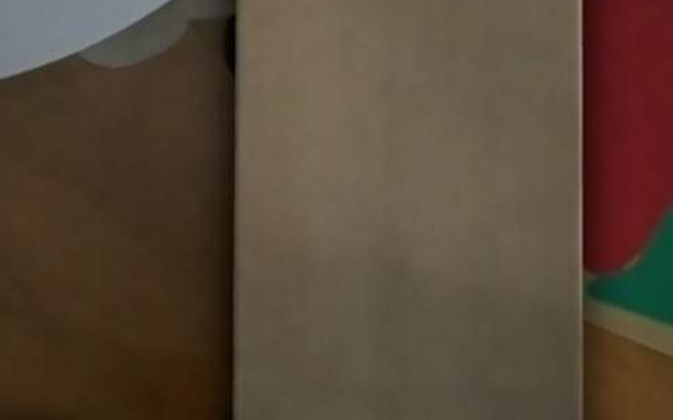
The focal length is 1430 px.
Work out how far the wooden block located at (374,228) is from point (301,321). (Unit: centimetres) 0.8 cm
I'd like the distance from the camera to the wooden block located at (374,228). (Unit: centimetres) 9.9 cm
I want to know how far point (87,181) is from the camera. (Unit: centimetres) 11.4 cm
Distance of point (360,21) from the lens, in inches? 3.9 in
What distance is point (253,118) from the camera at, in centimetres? 10.0 cm
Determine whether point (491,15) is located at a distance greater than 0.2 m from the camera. no
